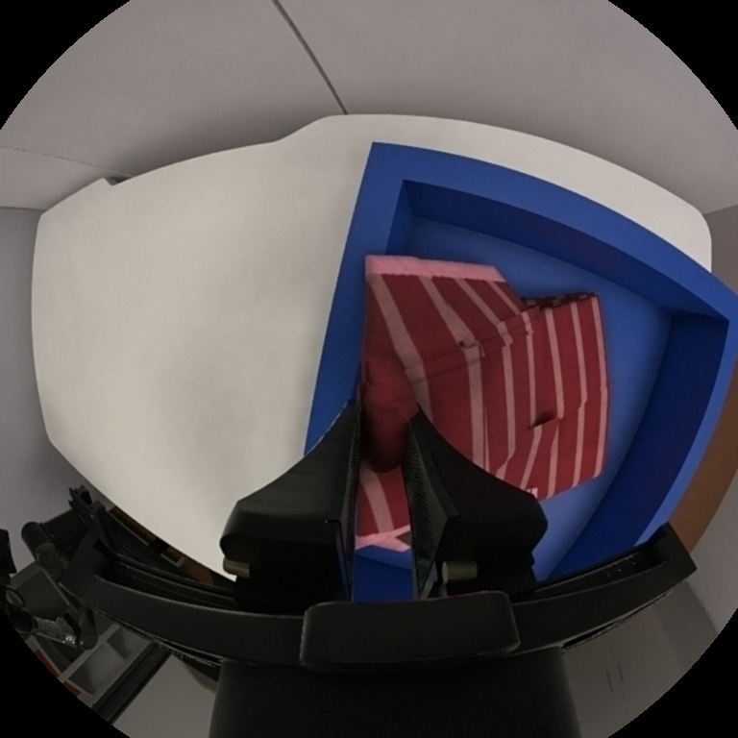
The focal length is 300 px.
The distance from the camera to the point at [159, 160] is 29.2cm.
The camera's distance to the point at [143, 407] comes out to 32.0cm.
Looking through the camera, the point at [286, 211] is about 23.0cm away.
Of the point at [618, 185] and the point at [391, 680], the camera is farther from the point at [618, 185].
